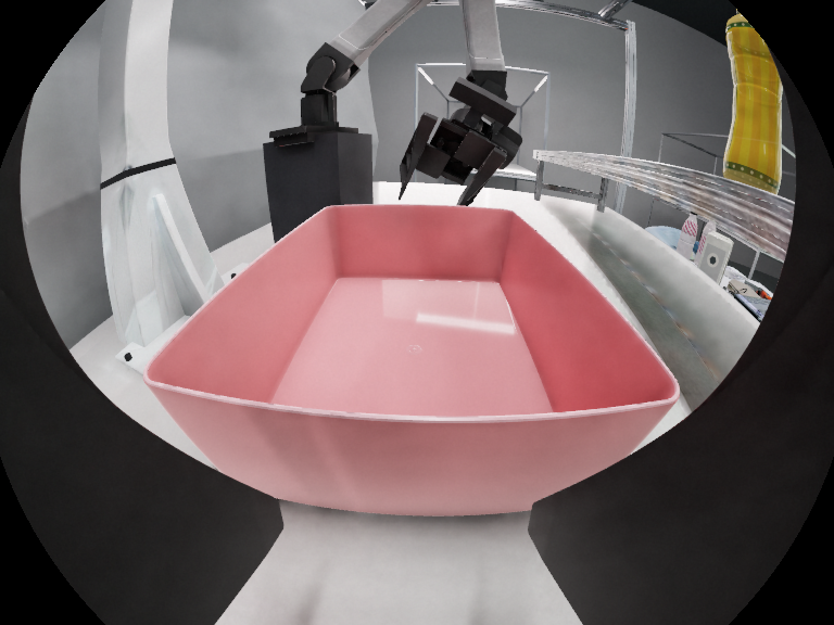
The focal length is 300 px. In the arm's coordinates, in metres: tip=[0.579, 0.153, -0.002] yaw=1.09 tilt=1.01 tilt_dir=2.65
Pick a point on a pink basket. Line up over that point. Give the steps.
Pink basket: pixel (485, 310)
Where the gripper would land: (407, 572)
Offset right in the picture ≈ 0.082 m
Offset up in the picture ≈ 0.259 m
Picture right, in the arm's axes = (cos(yaw), sin(yaw)) = (cos(1.09), sin(1.09)) = (0.462, 0.887)
Picture up, in the arm's axes = (-sin(yaw), cos(yaw)) = (-0.887, 0.462)
Move = offset right × picture right + offset up × picture up = 0.082 × (0.462, 0.887) + 0.259 × (-0.887, 0.462) = (-0.192, 0.192) m
Target = tip + move = (0.579, 0.153) + (-0.192, 0.192) = (0.387, 0.345) m
Distance to move = √((-0.192)² + 0.192²) = 0.272 m
Already lined up (within 0.02 m)? 0.272 ≥ 0.02, so no
